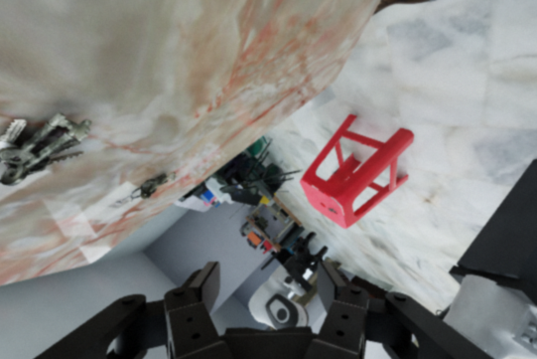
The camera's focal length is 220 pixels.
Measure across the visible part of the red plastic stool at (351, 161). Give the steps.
Actual size ~ 42.1 cm
Edges: (327, 143), (392, 191)
Apparent size = sqrt((392 - 327)**2 + (191 - 143)**2) = 81 px
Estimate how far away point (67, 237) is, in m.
0.385
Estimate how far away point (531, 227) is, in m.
0.522
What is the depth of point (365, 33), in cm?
78.2
